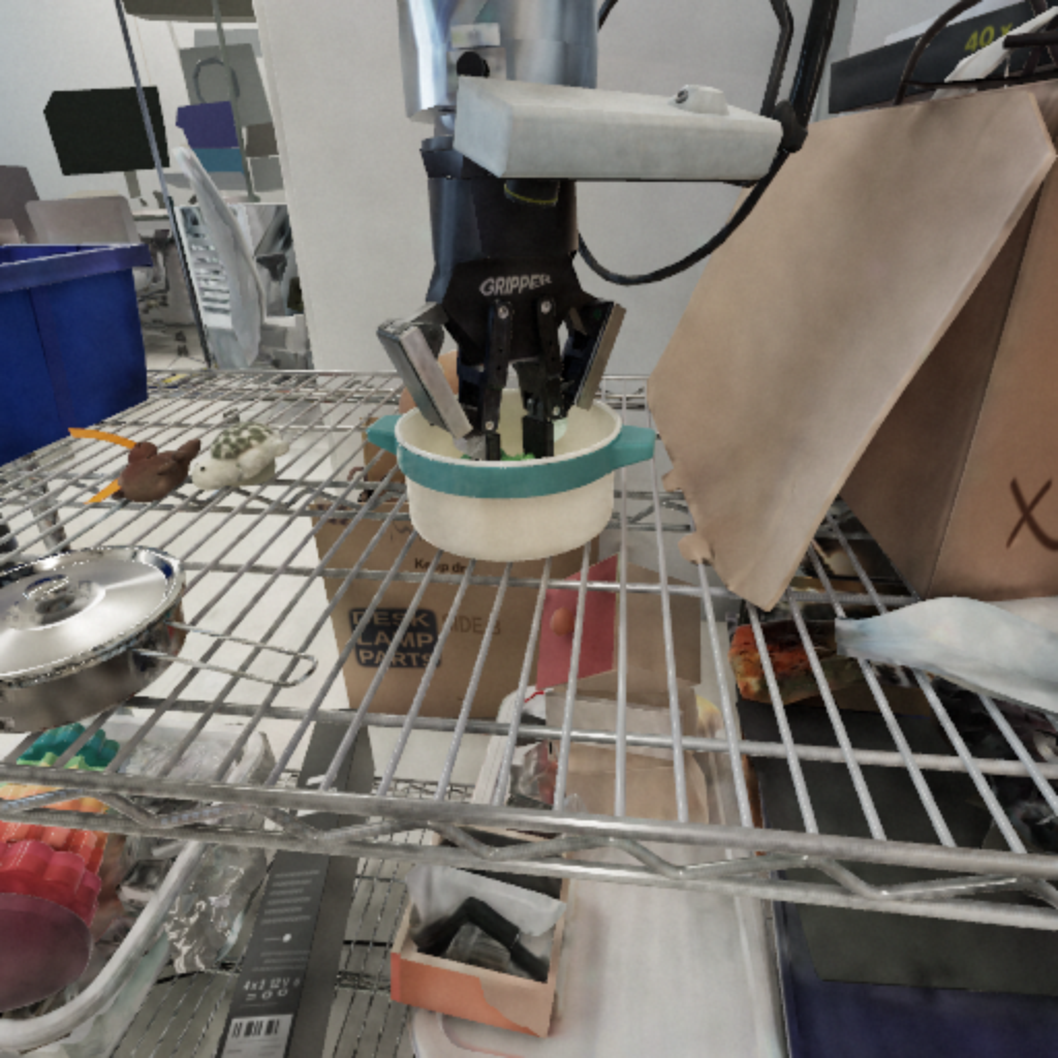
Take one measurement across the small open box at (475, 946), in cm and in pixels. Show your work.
Physical size ≈ 12.6 cm
Endpoints: (396, 936), (557, 958)
Size in pixels = √((557 - 396)² + (958 - 936)²) = 162 px
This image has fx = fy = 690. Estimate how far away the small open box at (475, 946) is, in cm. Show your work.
Distance from the camera = focal length · physical size / size in pixels = 690 · 12.6 / 162 = 53.7 cm
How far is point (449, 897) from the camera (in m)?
0.557
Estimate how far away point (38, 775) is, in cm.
23.7
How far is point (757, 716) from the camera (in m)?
0.769
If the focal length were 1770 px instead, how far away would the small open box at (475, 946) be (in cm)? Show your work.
Distance from the camera = focal length · physical size / size in pixels = 1770 · 12.6 / 162 = 137.7 cm
